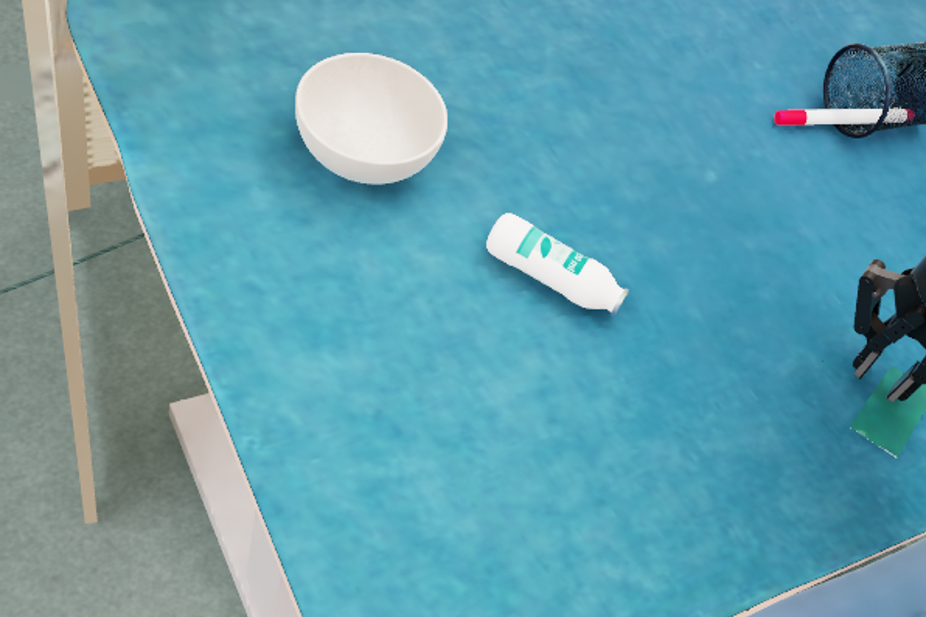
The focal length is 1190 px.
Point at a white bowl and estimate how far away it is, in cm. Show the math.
Pixel: (382, 98)
Endpoints: (296, 118), (447, 118)
Apparent size = 447 - 296 = 151 px
Actual size ≈ 11.9 cm
Depth = focal length · actual size / apparent size = 1190 · 11.9 / 151 = 93.8 cm
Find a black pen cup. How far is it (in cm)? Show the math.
Pixel: (922, 66)
Endpoints: (890, 45), (891, 128)
Apparent size = √((891 - 890)² + (128 - 45)²) = 83 px
Actual size ≈ 7.9 cm
Depth = focal length · actual size / apparent size = 1190 · 7.9 / 83 = 113.3 cm
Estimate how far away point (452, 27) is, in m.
1.100
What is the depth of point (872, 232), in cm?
111.3
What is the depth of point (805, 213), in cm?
110.1
